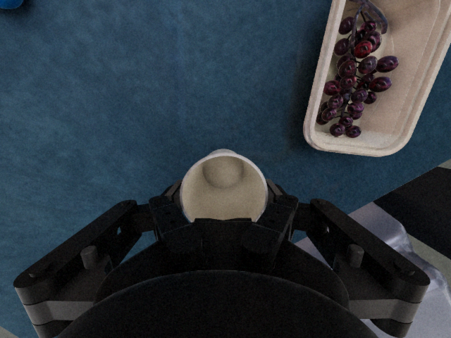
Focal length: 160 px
how much to move the arm left or right and up or down so it lines up with the spot at (429, 13)
[centimetres] Count right and up as positive. [+22, +17]
What's the distance from the claw tips to the spot at (62, 168) (centimetres)? 28
does the spot at (79, 7) fall within 20 centimeters of gripper tips nope
Going 3 centimeters along the direction the fingers point: short of the spot at (429, 13) still? yep
